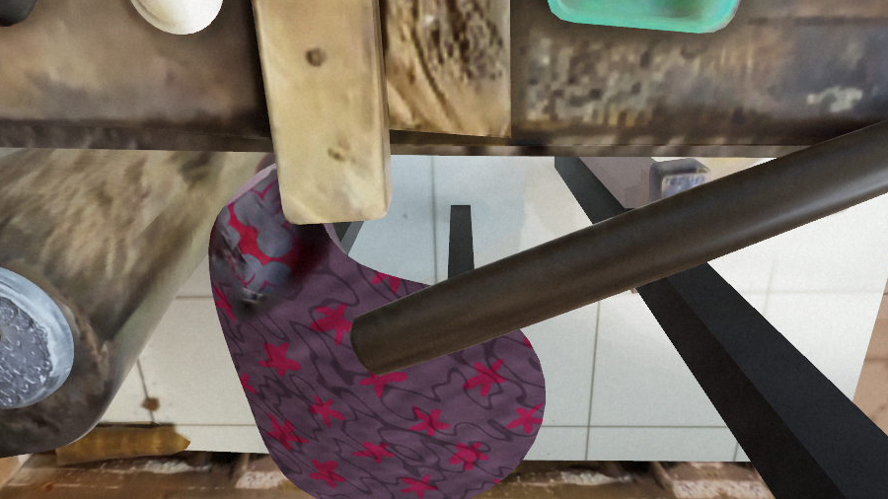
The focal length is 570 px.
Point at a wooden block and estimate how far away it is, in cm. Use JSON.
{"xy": [334, 87], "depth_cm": 14.5}
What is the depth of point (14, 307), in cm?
37.1
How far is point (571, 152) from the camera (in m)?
0.186
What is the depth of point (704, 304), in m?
0.398
